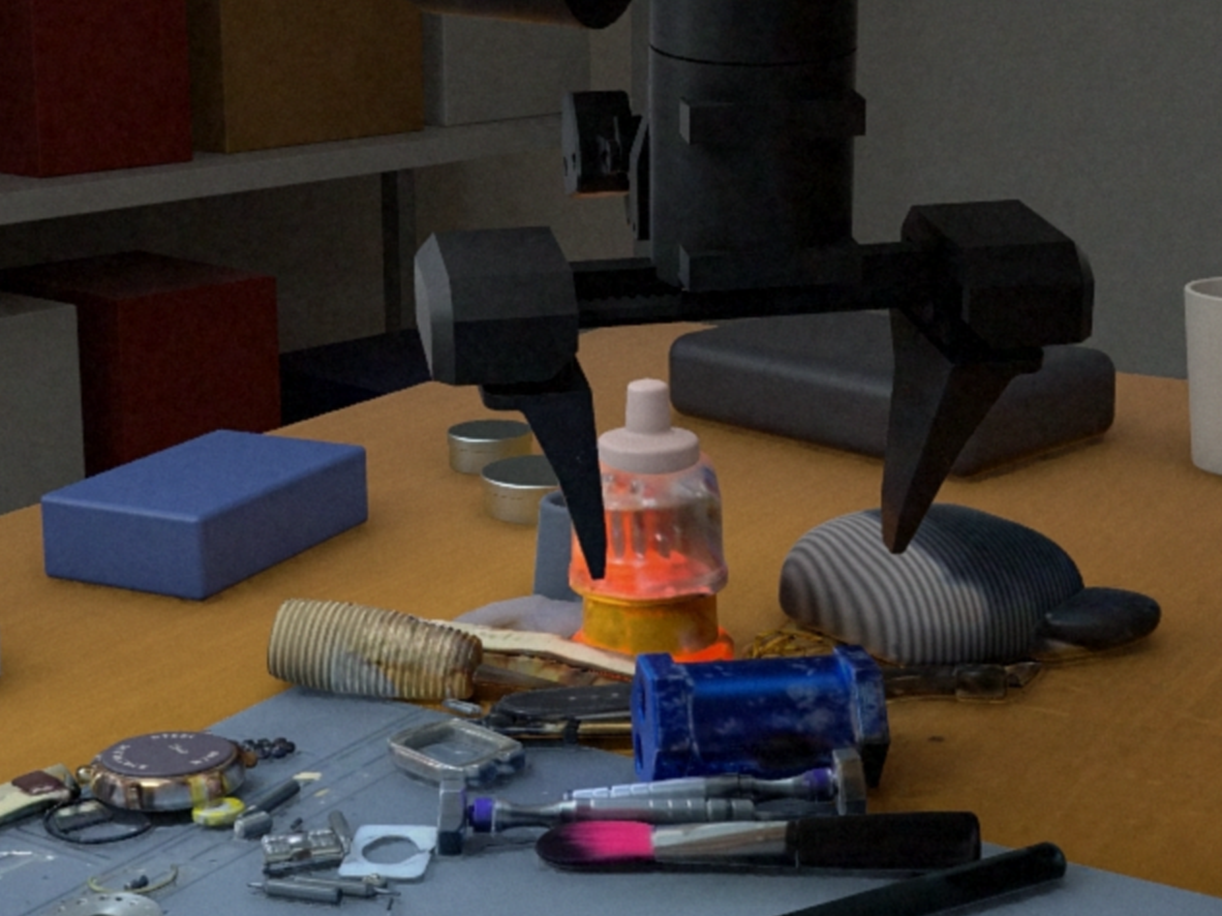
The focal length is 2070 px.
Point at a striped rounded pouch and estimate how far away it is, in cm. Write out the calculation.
Position in the image: (984, 603)
Endpoints: (778, 584), (1084, 584)
Size in pixels = 1084 - 778 = 306 px
Real size ≈ 11.0 cm
Distance = focal length * real size / size in pixels = 2070 * 11.0 / 306 = 74.4 cm
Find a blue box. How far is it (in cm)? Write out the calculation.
Position in the image: (237, 510)
Endpoints: (46, 576), (365, 458)
Size in pixels = sqrt((365 - 46)^2 + (576 - 458)^2) = 340 px
Real size ≈ 14.2 cm
Distance = focal length * real size / size in pixels = 2070 * 14.2 / 340 = 86.5 cm
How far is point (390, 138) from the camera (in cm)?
202.6
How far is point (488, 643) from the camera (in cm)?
72.9
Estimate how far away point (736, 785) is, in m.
0.600
